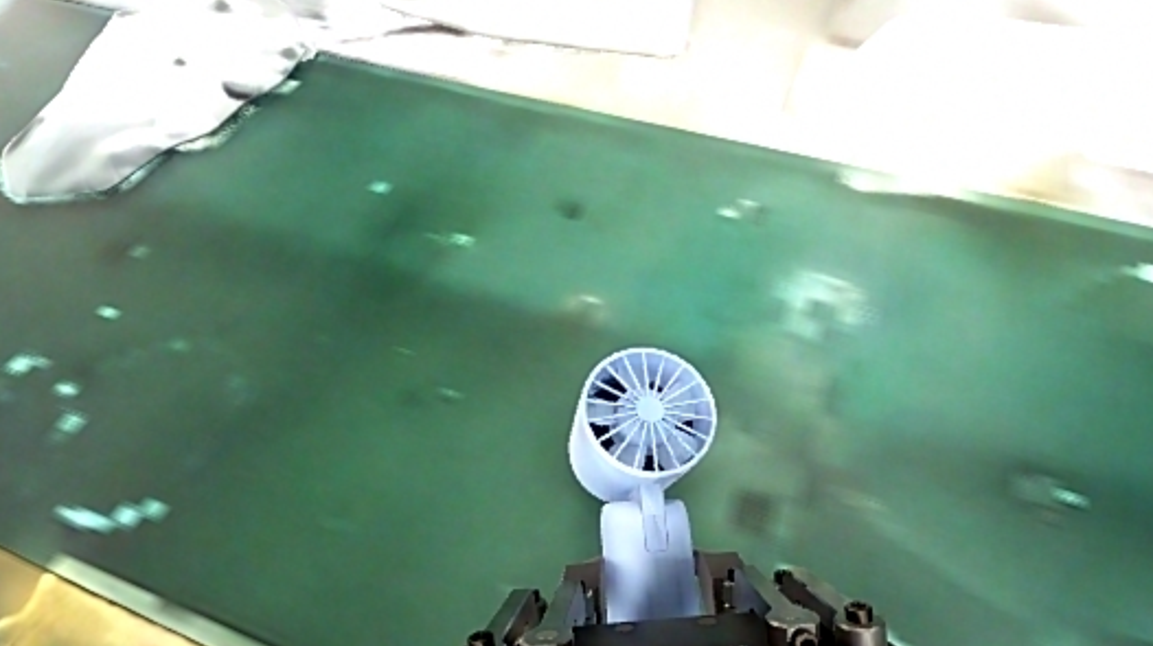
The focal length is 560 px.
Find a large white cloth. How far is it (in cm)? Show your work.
Location: (169, 90)
Edge pixels: (2, 161), (286, 4)
Size in pixels = sqrt((286 - 2)^2 + (161 - 4)^2) = 325 px
True size ≈ 23.8 cm
Distance = focal length * true size / size in pixels = 560 * 23.8 / 325 = 41.0 cm
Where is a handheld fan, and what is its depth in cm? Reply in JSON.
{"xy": [667, 423], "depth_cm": 22.0}
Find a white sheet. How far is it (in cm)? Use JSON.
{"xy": [1031, 75], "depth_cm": 41.1}
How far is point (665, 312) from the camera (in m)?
0.331
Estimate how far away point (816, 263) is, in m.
0.347
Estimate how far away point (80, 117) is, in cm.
40.2
